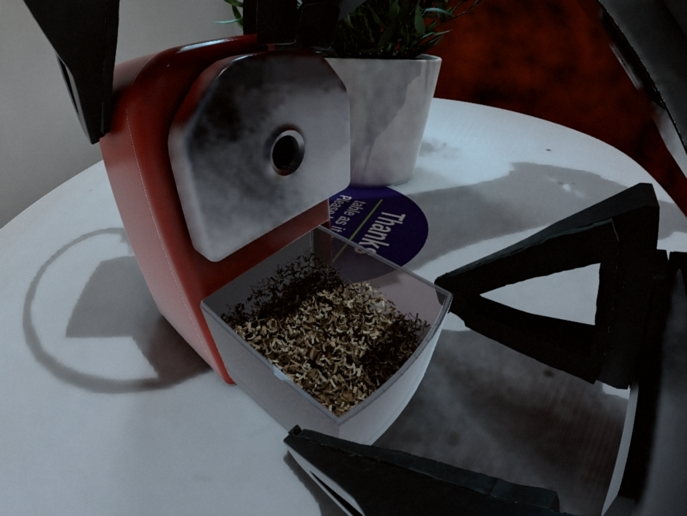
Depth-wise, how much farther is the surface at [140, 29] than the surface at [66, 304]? ~24.4 centimetres
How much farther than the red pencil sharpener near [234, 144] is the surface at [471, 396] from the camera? ~4.7 centimetres
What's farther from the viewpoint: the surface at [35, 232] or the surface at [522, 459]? the surface at [35, 232]
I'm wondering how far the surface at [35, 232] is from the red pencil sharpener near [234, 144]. ~29.3 centimetres
